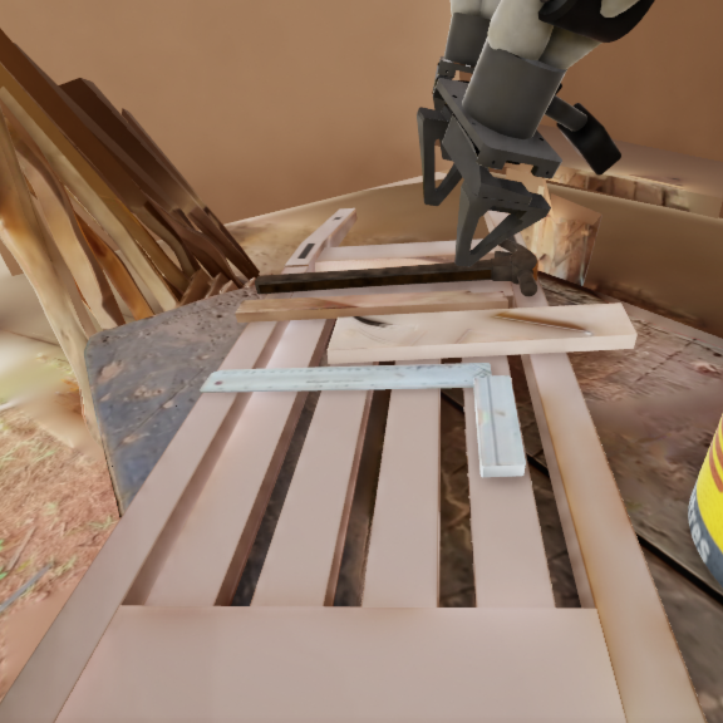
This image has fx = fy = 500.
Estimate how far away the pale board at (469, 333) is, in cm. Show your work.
Real size ≈ 30.0 cm
Edges: (330, 340), (632, 325)
Size in pixels = √((632 - 330)² + (340 - 325)²) = 302 px
Depth = focal length · real size / size in pixels = 500 · 30.0 / 302 = 49.7 cm
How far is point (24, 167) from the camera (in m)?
0.991
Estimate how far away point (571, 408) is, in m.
0.419
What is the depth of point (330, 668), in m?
0.262
